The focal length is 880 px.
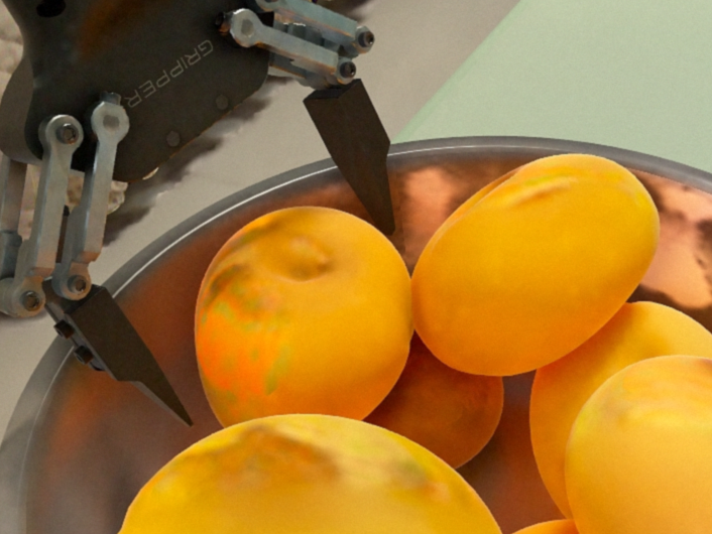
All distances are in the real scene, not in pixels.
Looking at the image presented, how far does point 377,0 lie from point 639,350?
4.776 feet

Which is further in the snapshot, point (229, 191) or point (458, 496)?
point (229, 191)

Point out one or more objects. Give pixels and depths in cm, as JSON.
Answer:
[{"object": "yellow peach", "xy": [333, 283], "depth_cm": 27.7}]

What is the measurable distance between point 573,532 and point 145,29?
18.2cm

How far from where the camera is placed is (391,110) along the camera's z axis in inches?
52.22

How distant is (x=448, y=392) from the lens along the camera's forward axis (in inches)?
11.99

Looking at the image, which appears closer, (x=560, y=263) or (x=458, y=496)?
(x=458, y=496)

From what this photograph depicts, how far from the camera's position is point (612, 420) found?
0.674 ft

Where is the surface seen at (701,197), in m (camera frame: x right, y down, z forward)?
(0.121, -0.024, 0.308)

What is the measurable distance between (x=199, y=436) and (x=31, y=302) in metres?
0.113

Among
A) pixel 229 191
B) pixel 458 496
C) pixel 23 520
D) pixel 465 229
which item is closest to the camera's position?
pixel 458 496

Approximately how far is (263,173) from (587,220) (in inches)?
39.22

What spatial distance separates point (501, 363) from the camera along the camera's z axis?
275 mm

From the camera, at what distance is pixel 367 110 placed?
306 millimetres

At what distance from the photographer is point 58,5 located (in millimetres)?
230

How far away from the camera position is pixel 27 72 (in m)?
0.235

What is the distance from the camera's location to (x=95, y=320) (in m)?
0.249

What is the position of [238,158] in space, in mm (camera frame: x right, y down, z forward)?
(-170, -157, 1270)
